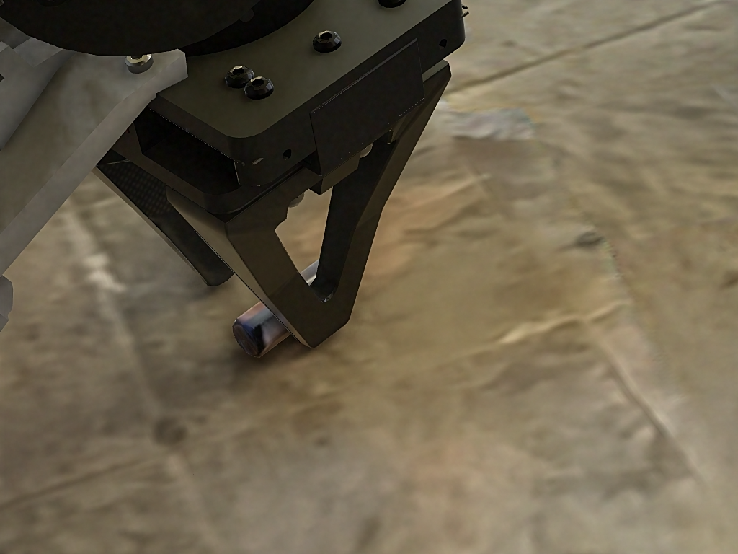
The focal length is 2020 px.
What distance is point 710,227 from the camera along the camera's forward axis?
51.0 centimetres

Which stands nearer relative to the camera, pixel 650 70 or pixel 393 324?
pixel 393 324

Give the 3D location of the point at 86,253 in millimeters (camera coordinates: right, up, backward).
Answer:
(-75, 6, -535)

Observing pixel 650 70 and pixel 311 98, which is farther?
pixel 650 70

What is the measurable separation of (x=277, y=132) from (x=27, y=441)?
0.124 metres

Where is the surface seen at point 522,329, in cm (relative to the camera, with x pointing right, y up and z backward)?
(3.8, -1.3, -49.3)

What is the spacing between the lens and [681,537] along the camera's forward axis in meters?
0.436

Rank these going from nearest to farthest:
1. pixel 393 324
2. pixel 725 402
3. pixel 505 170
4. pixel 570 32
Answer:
pixel 725 402
pixel 393 324
pixel 505 170
pixel 570 32

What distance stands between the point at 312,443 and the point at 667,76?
0.163 meters

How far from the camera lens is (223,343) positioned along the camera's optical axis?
19.78 inches

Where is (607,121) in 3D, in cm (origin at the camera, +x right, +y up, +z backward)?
(6.5, 4.2, -55.0)

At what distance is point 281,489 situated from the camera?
1.507 feet

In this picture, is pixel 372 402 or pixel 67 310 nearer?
pixel 372 402

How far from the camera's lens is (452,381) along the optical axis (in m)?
0.481

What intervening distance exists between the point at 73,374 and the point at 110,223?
5.8 centimetres

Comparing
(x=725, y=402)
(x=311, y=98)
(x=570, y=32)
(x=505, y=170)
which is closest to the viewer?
(x=311, y=98)

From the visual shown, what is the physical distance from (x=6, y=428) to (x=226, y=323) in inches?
2.40

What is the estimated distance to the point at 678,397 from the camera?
18.40 inches

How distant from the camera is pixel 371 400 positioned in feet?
1.571

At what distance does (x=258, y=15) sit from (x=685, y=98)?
174 millimetres

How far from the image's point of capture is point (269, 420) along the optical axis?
479 mm

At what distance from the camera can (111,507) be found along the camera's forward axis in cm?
46.2

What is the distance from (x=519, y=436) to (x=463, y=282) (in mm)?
57
